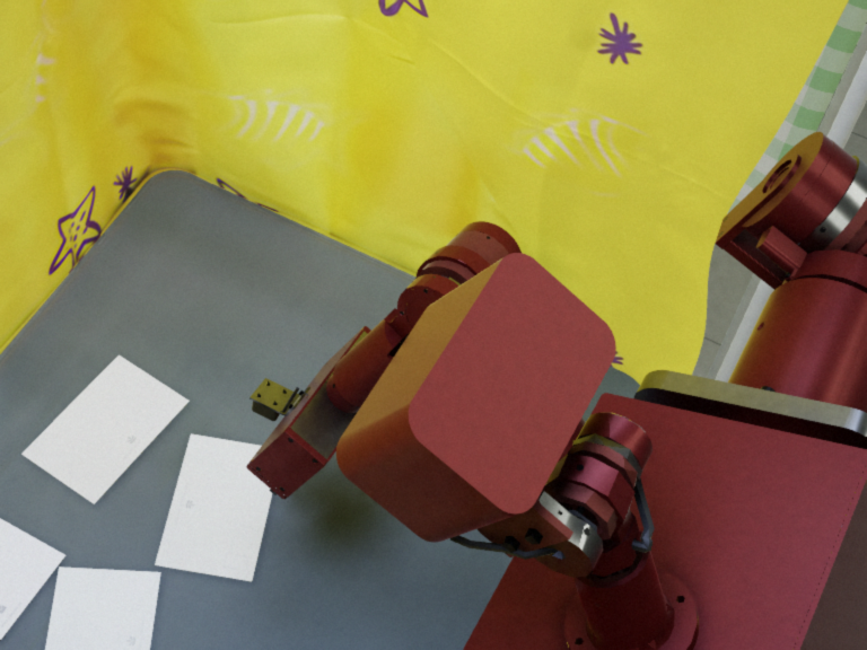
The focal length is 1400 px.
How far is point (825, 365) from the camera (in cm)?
86.6
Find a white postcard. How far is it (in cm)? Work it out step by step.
Position in the image: (230, 504)
Edges: (172, 497), (266, 519)
Size in the image = sqrt((266 - 172)^2 + (519 - 497)^2) = 97 px
True size: about 9.2 cm
Depth = focal length * true size / size in the image = 1400 * 9.2 / 97 = 132.8 cm
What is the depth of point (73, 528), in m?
1.31
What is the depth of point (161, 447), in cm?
136.9
